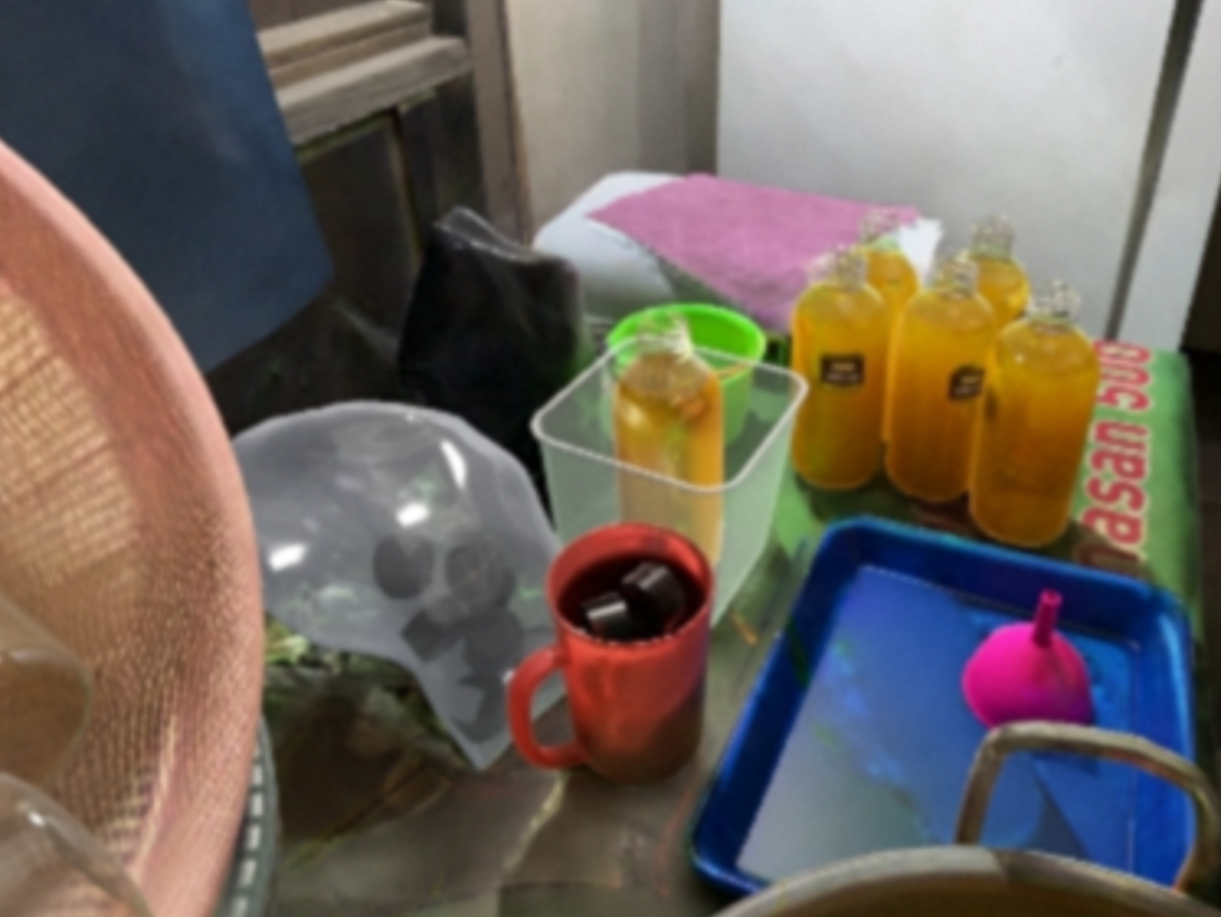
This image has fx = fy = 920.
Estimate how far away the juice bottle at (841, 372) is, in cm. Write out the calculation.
Real size ≈ 16.2 cm
Edge pixels: (841, 245), (841, 487)
Size in pixels = 487 - 245 = 242 px
Depth = focal length · real size / size in pixels = 920 · 16.2 / 242 = 61.6 cm
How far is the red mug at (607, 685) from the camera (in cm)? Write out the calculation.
Real size ≈ 11.7 cm
Edge pixels: (599, 775), (622, 524)
Size in pixels = √((622 - 599)² + (775 - 524)²) = 252 px
Depth = focal length · real size / size in pixels = 920 · 11.7 / 252 = 42.7 cm
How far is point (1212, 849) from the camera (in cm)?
26.2
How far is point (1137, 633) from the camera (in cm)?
50.3
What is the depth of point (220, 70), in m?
0.493
